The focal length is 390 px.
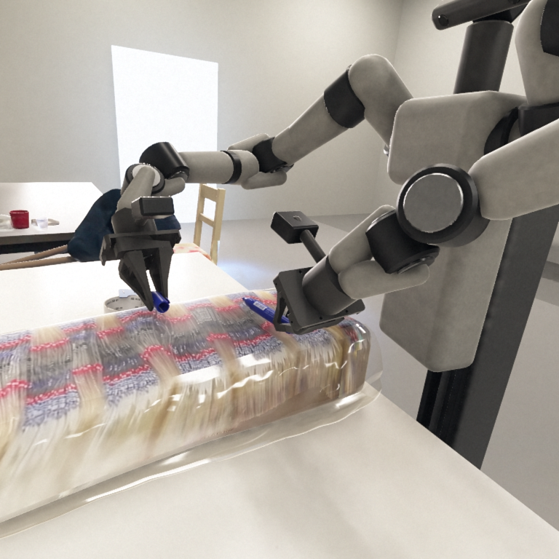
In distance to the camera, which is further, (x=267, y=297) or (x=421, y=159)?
(x=267, y=297)

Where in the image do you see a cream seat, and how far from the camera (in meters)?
(220, 193), 2.266 meters

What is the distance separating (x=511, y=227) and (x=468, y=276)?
129 millimetres

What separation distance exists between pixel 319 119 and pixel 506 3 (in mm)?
320

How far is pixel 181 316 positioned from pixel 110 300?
237mm

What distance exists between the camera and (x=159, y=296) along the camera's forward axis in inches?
20.40

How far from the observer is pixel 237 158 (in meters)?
0.76

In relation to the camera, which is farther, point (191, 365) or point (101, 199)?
point (101, 199)

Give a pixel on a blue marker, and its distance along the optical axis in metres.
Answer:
[253,303], 0.551 metres

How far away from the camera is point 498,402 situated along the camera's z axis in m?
0.75

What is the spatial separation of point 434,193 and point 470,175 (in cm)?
3.0

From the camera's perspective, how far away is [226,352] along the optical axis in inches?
18.81

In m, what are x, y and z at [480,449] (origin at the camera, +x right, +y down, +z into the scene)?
(0.409, 0.345, 0.790)

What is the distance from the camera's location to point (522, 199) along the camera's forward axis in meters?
0.28

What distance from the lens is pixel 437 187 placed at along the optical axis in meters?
0.30

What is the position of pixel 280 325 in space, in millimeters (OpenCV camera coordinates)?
(1, 58, 489)

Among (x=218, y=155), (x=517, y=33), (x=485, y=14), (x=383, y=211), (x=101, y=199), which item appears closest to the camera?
(x=383, y=211)

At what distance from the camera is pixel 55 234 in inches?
68.08

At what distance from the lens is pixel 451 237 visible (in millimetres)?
303
